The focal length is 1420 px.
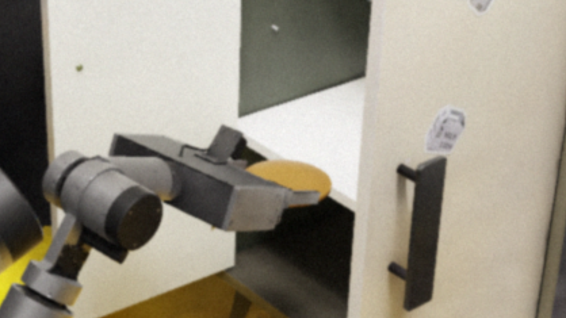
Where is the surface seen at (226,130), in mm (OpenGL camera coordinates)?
(-55, 28, -1390)

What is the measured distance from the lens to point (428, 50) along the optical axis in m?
1.079

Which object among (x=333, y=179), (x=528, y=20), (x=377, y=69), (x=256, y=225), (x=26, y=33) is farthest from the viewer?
(x=26, y=33)

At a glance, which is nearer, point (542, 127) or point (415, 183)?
point (415, 183)

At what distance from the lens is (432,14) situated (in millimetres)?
1064

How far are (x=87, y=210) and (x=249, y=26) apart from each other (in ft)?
1.699

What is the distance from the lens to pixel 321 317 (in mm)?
1665

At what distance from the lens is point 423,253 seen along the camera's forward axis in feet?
3.673

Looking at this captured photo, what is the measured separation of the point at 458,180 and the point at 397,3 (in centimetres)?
20.3

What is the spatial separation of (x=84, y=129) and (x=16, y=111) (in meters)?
0.961

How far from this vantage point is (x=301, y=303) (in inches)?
66.44

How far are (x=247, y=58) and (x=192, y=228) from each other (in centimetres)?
21.0

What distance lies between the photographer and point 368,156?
1.087 metres

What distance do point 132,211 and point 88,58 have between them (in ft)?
1.178

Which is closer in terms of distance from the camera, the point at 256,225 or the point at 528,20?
the point at 528,20

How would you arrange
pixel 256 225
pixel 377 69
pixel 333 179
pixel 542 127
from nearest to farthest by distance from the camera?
pixel 377 69 → pixel 542 127 → pixel 256 225 → pixel 333 179

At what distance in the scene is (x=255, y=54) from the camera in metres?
1.663

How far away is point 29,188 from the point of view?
2535 millimetres

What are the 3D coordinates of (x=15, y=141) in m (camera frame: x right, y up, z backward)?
(-0.469, 0.031, -2.469)

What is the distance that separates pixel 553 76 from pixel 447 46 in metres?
0.156

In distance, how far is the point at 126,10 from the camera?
148.4cm

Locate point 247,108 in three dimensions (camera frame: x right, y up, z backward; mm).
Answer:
(-43, 60, -1690)

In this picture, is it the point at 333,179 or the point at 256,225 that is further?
the point at 333,179
